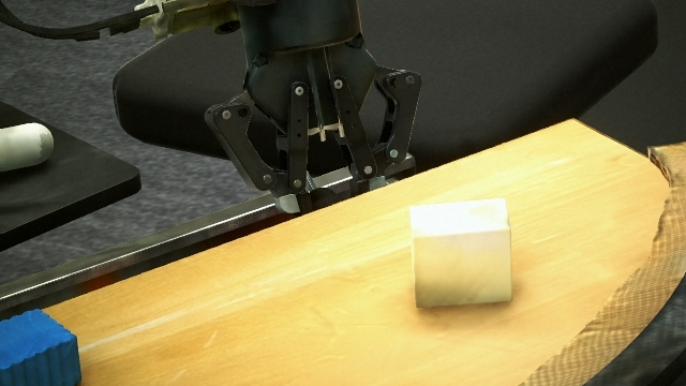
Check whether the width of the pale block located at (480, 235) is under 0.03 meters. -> no
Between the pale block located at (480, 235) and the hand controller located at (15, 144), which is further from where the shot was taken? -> the hand controller
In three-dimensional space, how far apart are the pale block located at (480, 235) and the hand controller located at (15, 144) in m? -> approximately 0.62 meters
